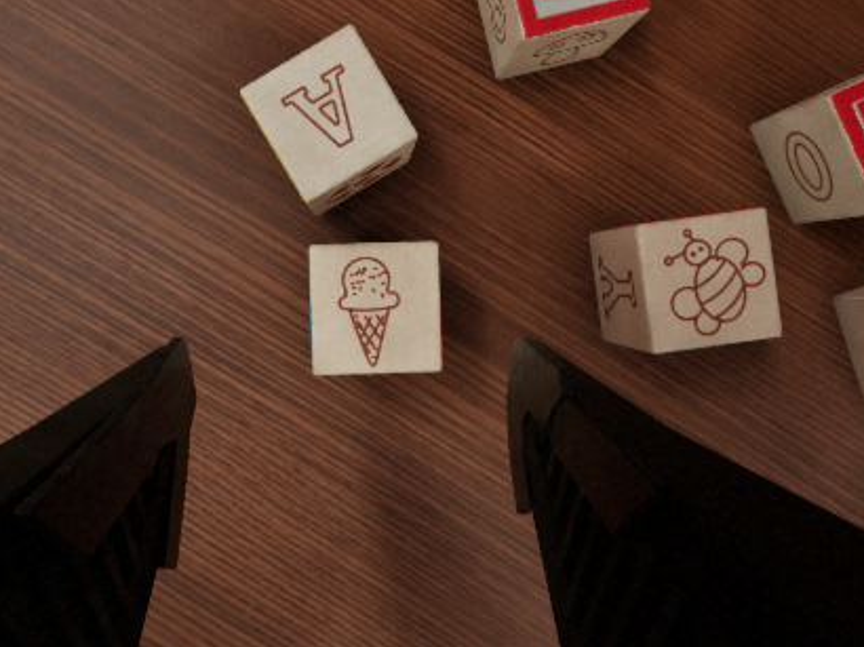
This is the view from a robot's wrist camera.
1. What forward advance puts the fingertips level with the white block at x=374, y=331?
1.4 in
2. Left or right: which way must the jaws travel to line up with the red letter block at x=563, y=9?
right
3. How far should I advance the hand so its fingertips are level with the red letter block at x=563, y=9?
3.0 in
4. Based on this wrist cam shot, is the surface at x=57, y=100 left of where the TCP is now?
yes
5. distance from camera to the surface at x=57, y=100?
6.7 in
